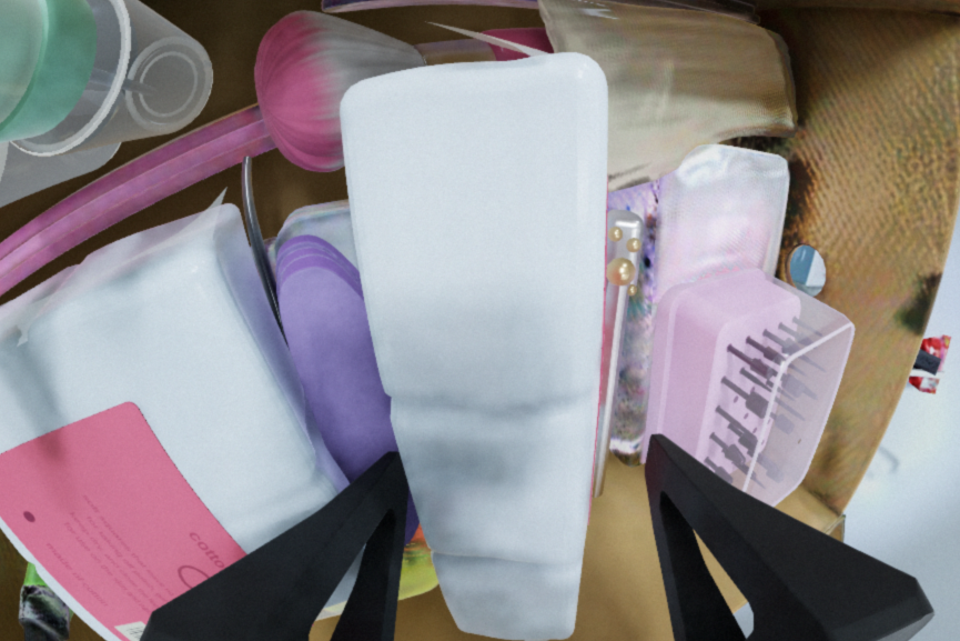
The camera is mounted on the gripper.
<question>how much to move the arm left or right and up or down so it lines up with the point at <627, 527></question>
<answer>4.2 centimeters right, 7.3 centimeters down.</answer>
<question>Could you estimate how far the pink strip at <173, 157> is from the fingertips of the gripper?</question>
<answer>~11.8 centimeters.</answer>
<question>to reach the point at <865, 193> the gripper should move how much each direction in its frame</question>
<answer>12.6 centimeters right, 6.4 centimeters up, 5.3 centimeters forward.</answer>
